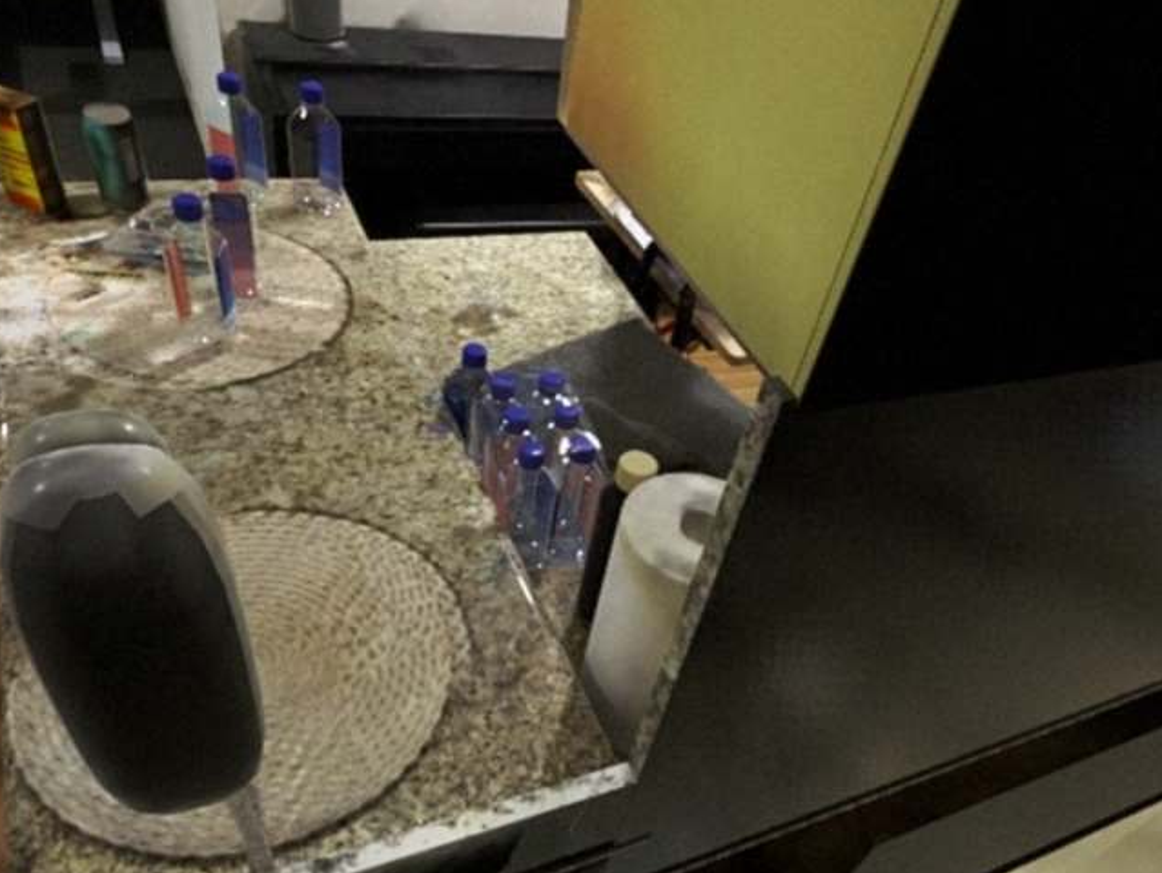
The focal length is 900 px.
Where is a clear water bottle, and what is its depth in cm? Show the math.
Location: (190, 283)
Edge pixels: (190, 222), (209, 347)
Apparent span = √((209 - 190)² + (347 - 222)²) = 126 px
True span ≈ 15.0 cm
Depth = focal length × true span / apparent span = 900 × 15.0 / 126 = 107.1 cm
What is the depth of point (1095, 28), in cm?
34.9
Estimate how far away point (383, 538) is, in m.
0.967
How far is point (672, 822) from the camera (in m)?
0.816
